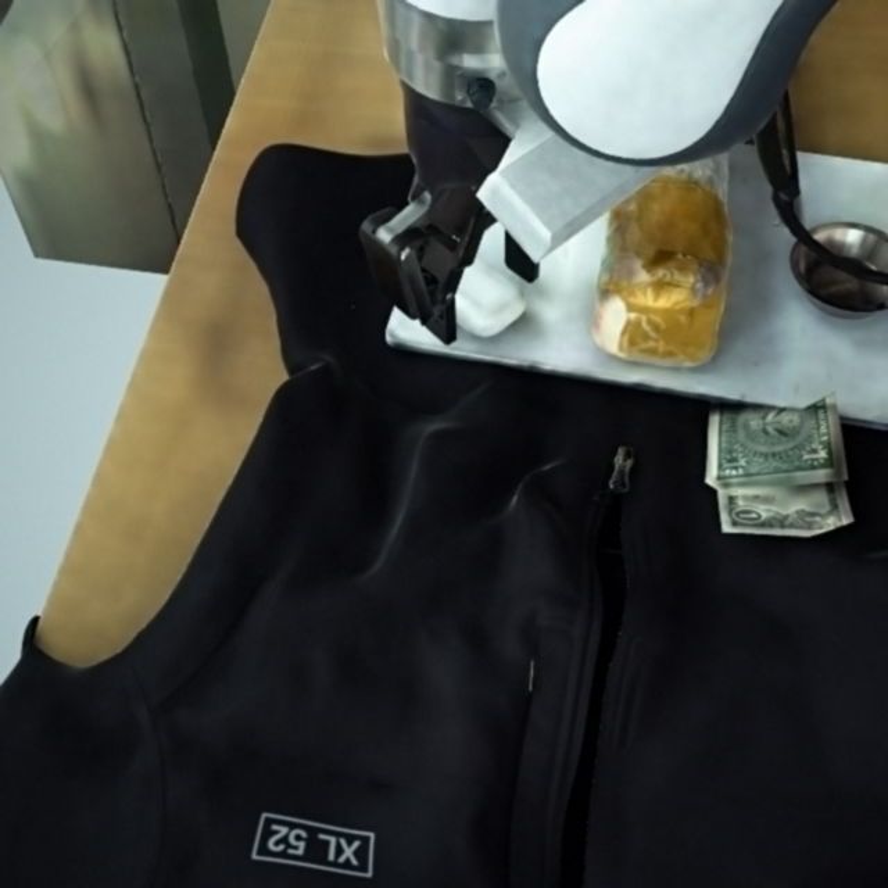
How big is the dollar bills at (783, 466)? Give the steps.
Real size ≈ 7.0 cm
Opposite edges: (706, 473), (846, 462)
Size in the image = √((846 - 706)² + (473 - 462)²) = 140 px
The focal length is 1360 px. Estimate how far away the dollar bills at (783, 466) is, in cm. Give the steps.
Distance = focal length · real size / size in the image = 1360 · 7.0 / 140 = 68.0 cm
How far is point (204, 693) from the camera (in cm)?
63.2
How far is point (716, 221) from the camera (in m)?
0.724
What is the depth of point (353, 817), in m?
0.607
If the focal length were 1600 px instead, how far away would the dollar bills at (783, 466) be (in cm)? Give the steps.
Distance = focal length · real size / size in the image = 1600 · 7.0 / 140 = 80.0 cm
